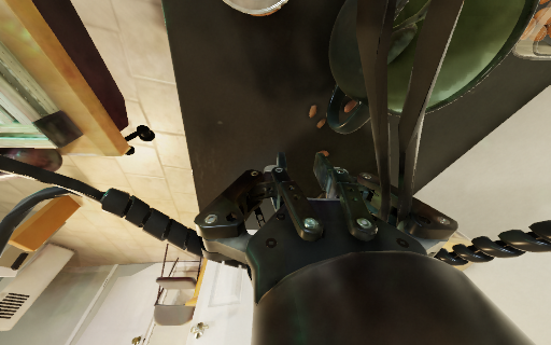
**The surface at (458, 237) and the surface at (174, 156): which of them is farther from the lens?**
surface at (174, 156)

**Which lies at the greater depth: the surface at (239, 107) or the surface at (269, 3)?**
surface at (239, 107)

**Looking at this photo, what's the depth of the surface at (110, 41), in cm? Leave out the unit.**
74.1

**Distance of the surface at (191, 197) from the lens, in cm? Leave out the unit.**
150.7

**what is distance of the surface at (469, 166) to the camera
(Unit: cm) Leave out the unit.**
29.4

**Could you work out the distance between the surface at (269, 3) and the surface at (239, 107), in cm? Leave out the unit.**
12.4

